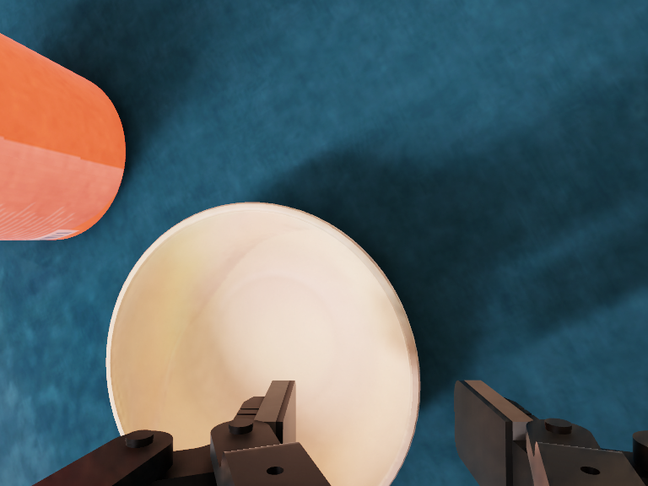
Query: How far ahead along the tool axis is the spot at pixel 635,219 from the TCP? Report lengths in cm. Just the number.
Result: 3.5
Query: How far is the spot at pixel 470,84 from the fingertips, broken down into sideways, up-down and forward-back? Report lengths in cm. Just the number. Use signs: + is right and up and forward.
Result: [+4.4, +11.7, +5.0]
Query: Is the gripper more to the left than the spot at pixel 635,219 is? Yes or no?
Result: Yes.
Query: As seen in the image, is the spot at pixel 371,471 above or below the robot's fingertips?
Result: Below.
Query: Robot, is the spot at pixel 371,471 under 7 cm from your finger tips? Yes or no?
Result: Yes.
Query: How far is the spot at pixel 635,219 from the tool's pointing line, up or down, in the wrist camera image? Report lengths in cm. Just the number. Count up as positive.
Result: +6.1
